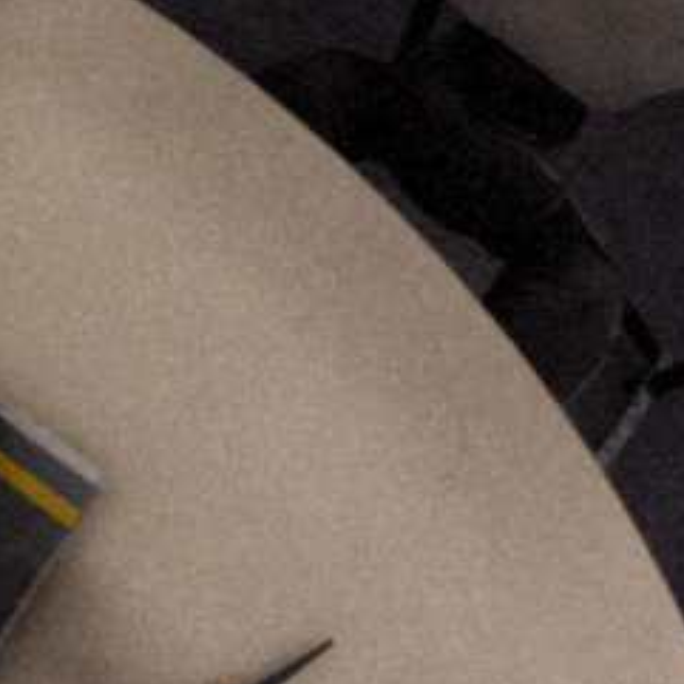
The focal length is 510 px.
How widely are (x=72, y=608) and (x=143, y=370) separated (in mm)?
82

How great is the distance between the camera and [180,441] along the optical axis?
15.3 cm

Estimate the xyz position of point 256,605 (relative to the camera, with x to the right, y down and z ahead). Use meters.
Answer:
(-0.024, 0.081, 0.142)

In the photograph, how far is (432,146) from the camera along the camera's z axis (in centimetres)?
30.6

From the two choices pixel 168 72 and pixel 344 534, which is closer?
pixel 344 534

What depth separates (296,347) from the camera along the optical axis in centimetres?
17.4

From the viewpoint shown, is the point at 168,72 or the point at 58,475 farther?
the point at 168,72

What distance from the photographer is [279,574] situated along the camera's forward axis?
0.15 meters

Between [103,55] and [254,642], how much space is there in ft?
0.85

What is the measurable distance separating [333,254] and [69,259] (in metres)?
0.10

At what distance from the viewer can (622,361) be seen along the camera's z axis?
4.083ft

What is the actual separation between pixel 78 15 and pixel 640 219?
67.42 inches

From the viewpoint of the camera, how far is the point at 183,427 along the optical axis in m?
0.15

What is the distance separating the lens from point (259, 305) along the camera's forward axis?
0.578 feet

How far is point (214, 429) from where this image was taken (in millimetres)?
157

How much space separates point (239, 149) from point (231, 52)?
1.33 meters

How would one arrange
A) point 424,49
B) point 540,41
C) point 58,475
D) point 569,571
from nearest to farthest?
1. point 58,475
2. point 569,571
3. point 540,41
4. point 424,49

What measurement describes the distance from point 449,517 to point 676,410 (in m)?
1.44

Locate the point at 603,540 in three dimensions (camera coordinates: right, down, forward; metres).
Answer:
(0.112, 0.075, 0.183)

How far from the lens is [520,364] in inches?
7.78

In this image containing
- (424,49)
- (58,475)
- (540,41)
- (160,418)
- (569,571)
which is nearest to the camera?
(58,475)

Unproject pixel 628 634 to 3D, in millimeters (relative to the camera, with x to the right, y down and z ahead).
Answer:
(132, 116, 174)
